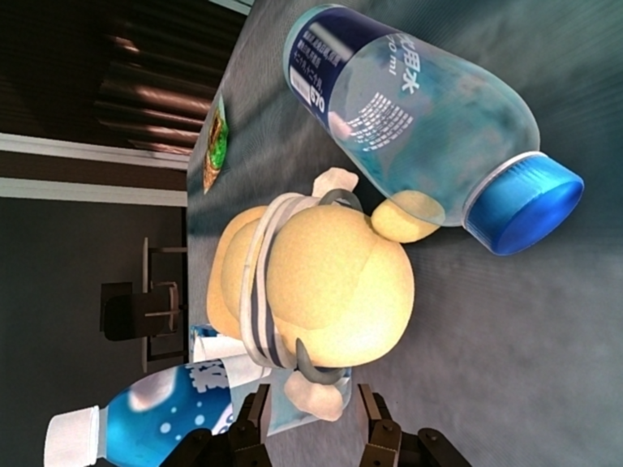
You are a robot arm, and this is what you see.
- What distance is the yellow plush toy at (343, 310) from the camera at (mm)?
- Estimated at 157 mm.
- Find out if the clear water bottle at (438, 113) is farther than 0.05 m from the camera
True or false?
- true
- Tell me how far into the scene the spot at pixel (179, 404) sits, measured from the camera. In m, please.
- It's about 0.191 m away.
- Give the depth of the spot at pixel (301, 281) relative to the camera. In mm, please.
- 162 mm, roughly.
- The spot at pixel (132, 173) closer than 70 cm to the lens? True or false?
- false
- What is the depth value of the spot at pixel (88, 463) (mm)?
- I'd estimate 178 mm.
